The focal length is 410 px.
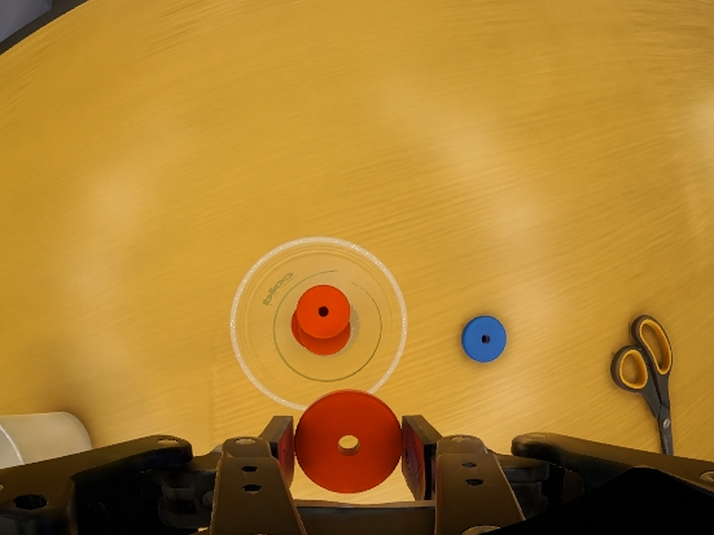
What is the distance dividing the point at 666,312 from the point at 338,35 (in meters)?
0.43

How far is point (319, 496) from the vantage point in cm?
29.7

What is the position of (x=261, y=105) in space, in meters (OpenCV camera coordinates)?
(-0.087, -0.150, 0.345)

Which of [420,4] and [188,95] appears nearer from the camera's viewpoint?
[188,95]

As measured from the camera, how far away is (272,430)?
0.11m

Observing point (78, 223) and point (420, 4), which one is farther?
point (420, 4)

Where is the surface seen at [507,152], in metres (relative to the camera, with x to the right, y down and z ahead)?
(0.139, -0.106, 0.347)

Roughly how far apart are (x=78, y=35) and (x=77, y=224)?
0.26 metres

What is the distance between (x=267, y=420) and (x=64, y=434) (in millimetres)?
182

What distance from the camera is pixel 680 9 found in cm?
40.5

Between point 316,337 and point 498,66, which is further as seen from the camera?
point 498,66

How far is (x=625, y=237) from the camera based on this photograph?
0.34 meters

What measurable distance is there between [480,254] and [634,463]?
0.28 metres

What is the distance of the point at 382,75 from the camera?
354 millimetres

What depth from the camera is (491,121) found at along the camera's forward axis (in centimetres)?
35.1

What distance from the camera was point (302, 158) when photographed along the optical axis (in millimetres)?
338

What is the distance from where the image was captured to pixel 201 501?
0.08 meters
